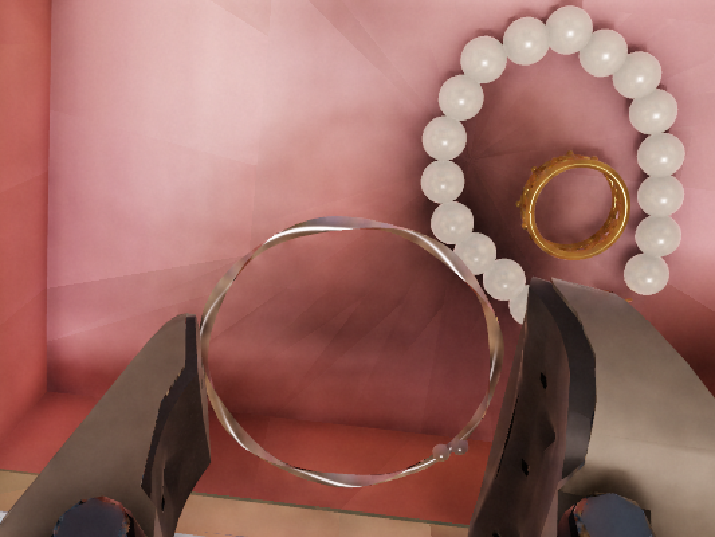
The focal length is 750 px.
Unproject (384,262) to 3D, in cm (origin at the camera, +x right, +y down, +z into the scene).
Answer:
(0.7, -0.1, 18.4)

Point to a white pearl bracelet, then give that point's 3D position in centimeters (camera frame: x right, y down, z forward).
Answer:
(663,239), at (6.9, -0.7, 17.1)

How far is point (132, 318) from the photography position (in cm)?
18.9

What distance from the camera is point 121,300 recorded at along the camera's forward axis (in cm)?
18.7

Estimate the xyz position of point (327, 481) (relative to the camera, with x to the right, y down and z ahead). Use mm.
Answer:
(-6, 40, 141)

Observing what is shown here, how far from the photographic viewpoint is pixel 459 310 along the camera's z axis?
188 mm

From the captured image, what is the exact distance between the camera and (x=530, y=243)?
7.20 inches

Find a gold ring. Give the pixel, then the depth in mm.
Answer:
[546, 175], 166 mm

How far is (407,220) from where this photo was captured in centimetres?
18.1

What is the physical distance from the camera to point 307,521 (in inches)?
6.23

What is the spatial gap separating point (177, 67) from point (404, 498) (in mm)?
111

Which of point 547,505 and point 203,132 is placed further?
point 203,132

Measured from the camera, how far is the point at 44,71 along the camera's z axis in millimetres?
168

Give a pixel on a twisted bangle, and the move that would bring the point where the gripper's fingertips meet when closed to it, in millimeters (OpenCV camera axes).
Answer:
(421, 240), offset (12, -16, -10)

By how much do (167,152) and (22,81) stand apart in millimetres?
34

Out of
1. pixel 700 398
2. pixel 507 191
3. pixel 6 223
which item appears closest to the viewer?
pixel 700 398

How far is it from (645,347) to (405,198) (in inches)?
3.82

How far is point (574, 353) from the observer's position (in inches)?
3.44

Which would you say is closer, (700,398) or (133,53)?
(700,398)

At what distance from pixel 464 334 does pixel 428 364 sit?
0.012 m
